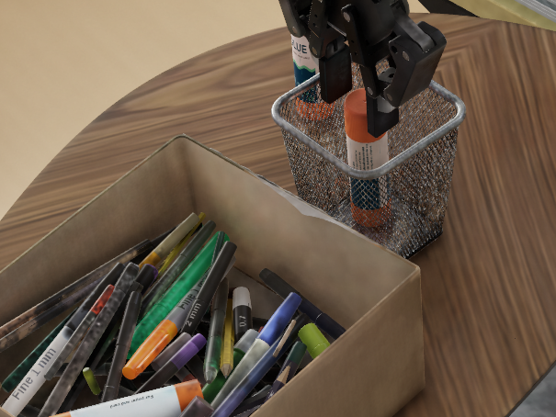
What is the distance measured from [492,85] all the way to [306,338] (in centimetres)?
31.2

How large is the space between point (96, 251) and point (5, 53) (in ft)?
5.492

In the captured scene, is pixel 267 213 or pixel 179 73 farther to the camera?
pixel 179 73

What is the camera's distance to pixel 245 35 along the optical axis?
3.086 m

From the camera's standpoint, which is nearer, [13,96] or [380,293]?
[380,293]

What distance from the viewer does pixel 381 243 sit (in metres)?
1.477

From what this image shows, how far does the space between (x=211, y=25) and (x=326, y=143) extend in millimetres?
1600

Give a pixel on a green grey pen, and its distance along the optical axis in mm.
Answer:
(213,339), 1409 mm

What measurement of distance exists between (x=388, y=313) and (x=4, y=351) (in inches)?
9.79

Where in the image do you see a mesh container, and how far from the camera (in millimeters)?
[405,237], 1529 millimeters

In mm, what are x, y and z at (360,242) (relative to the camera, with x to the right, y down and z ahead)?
(51, 21, 1391)

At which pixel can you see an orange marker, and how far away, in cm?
(175,323), 142.4 cm

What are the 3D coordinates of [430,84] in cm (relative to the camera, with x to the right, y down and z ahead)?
(9.9, -8.1, 147.5)

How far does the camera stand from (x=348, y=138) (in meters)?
1.486

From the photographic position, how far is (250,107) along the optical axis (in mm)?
1631

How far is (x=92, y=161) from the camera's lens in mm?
1604

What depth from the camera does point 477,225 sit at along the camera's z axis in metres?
1.536

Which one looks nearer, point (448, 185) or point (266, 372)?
point (266, 372)

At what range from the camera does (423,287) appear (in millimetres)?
1500

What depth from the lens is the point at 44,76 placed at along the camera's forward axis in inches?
120.29
